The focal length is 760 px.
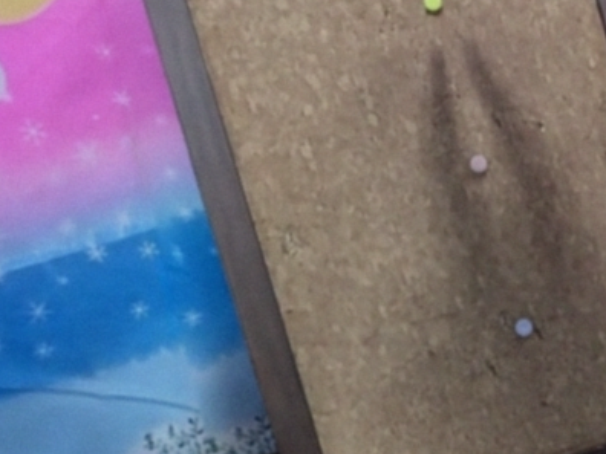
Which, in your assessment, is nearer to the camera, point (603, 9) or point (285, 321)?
point (285, 321)

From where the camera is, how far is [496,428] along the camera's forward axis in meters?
0.465

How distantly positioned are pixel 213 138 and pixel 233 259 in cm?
7.4

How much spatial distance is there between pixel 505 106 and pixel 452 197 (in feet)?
0.224

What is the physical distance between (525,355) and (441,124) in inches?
6.09

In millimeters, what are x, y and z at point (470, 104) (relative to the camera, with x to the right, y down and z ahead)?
(106, -76, 485)

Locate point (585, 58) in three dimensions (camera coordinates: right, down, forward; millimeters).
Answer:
(181, -107, 494)

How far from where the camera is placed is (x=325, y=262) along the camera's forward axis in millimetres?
468

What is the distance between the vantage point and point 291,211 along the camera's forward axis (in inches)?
18.50

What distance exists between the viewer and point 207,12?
48.0 centimetres

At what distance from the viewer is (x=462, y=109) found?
48.4 centimetres

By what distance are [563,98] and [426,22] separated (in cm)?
10.0

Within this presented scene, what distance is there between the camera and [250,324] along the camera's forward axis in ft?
1.503

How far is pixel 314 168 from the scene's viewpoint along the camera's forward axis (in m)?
0.474

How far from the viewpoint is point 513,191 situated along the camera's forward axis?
481 mm
